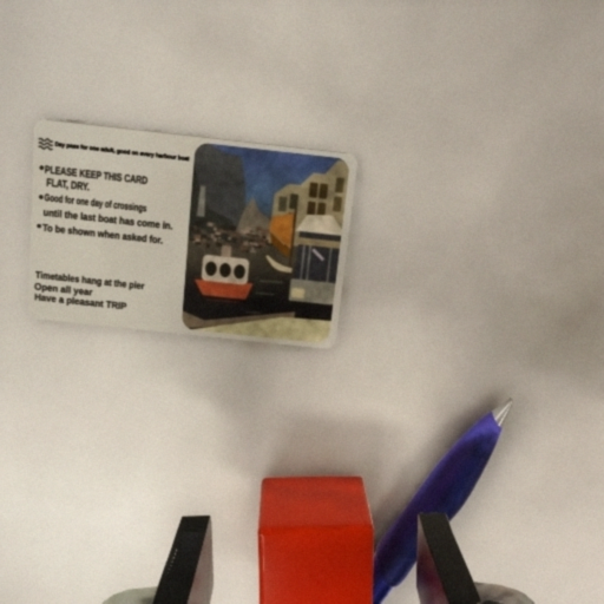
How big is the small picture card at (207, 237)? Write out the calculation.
True span ≈ 8.6 cm
Opposite edges: (30, 217), (346, 253)
Apparent span = √((346 − 30)² + (253 − 217)²) = 318 px
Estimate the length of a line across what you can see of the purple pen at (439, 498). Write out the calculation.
True span ≈ 1.3 cm
Opposite edges: (421, 485), (457, 512)
Apparent span = √((457 − 421)² + (512 − 485)²) = 45 px
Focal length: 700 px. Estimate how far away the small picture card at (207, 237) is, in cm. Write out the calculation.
Distance from the camera = focal length × true span ÷ apparent span = 700 × 8.6 ÷ 318 = 18.9 cm
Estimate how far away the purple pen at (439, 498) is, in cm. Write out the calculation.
Distance from the camera = focal length × true span ÷ apparent span = 700 × 1.3 ÷ 45 = 20.2 cm
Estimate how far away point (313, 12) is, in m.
0.179
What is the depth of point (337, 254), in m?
0.190
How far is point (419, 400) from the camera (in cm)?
20.0
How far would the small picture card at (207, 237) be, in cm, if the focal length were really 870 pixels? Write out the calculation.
Distance from the camera = focal length × true span ÷ apparent span = 870 × 8.6 ÷ 318 = 23.5 cm
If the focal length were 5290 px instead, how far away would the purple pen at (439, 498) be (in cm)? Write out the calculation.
Distance from the camera = focal length × true span ÷ apparent span = 5290 × 1.3 ÷ 45 = 152.8 cm
